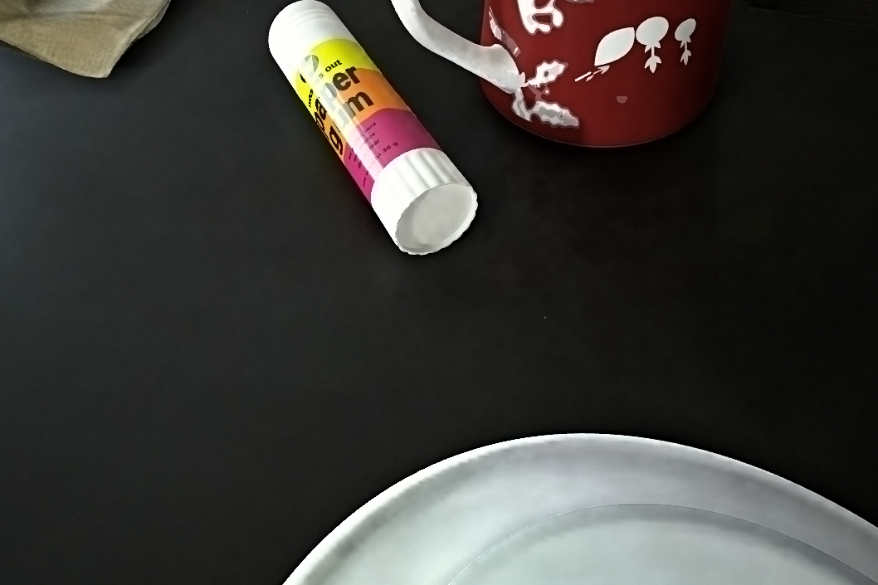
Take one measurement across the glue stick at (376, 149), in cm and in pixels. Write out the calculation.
True span ~ 2.9 cm
Opposite edges: (348, 171), (417, 119)
Apparent span = sqrt((417 - 348)**2 + (171 - 119)**2) = 86 px
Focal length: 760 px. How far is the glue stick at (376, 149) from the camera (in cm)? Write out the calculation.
Depth = focal length * true span / apparent span = 760 * 2.9 / 86 = 25.6 cm
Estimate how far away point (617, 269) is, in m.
0.25
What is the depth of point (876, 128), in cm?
28.1
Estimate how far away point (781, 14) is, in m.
0.33
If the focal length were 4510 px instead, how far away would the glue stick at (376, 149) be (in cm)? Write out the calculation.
Depth = focal length * true span / apparent span = 4510 * 2.9 / 86 = 152.1 cm
